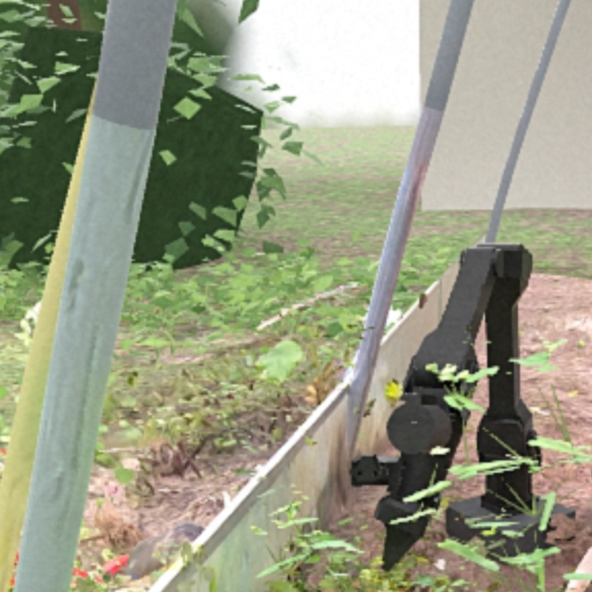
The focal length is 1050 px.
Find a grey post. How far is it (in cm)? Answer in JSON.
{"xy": [408, 188], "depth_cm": 148.4}
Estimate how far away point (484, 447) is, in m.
1.532
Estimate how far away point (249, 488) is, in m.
1.192
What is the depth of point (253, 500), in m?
1.196
